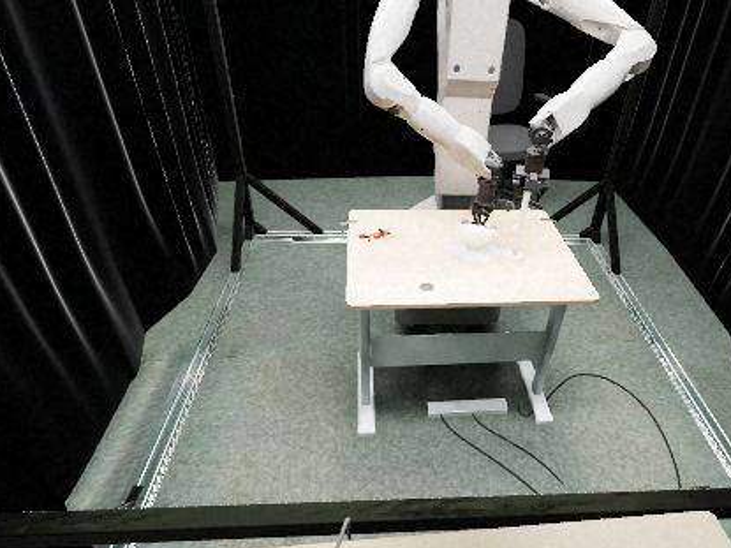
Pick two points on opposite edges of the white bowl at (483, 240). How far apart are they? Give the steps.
Real span ≈ 13.1 cm
Edges: (456, 232), (494, 240)
Span in the image = √((494 − 456)² + (240 − 232)²) = 39 px
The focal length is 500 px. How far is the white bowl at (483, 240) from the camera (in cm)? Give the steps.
Distance from the camera = focal length × real span ÷ span in the image = 500 × 13.1 ÷ 39 = 167.9 cm
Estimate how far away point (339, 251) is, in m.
2.877
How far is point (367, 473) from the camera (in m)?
1.734
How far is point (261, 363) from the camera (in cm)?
212.8
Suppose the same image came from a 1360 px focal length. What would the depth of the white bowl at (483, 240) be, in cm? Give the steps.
Distance from the camera = focal length × real span ÷ span in the image = 1360 × 13.1 ÷ 39 = 456.8 cm
